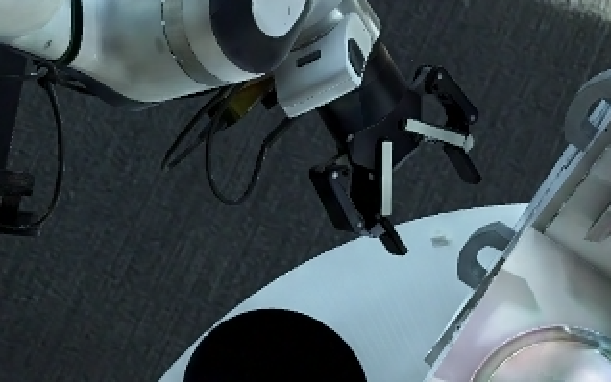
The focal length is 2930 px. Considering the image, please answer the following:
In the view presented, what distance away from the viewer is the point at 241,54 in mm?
2159

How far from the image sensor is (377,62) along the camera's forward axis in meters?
2.285

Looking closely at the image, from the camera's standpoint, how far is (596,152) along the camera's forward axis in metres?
2.131

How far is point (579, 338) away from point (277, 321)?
0.459 m

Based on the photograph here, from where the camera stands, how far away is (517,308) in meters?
2.254

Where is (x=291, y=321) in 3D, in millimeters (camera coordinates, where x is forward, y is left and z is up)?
(2645, 13, -118)

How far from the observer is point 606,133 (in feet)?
6.889

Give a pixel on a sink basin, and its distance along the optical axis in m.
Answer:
(529, 363), 2.269 m

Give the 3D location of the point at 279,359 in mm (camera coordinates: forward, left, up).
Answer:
(2673, 24, -154)

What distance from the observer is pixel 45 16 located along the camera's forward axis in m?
2.025

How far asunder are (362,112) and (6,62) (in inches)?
20.15

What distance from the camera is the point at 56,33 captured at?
216.7cm

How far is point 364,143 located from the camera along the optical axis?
2.315 meters
